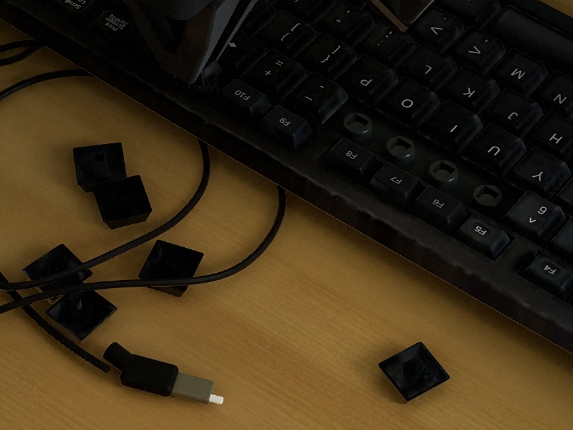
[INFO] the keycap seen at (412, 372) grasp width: 18 mm
